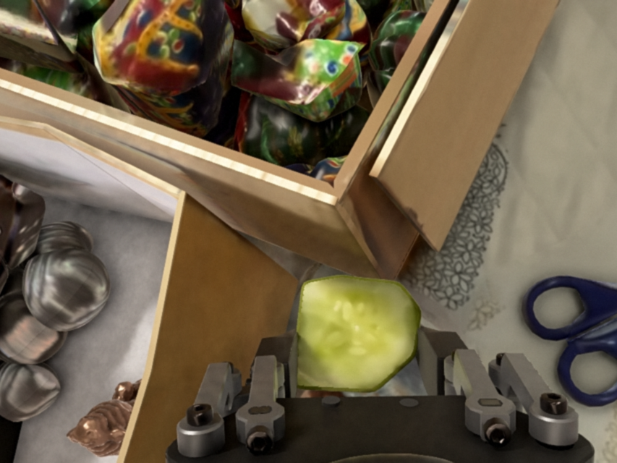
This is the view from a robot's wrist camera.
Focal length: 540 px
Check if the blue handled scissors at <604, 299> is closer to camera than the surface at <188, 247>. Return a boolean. False
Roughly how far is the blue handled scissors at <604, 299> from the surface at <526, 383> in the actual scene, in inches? About 7.2 in.
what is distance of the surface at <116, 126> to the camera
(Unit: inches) About 8.2 in.
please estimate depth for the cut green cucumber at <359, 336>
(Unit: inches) About 8.3 in.
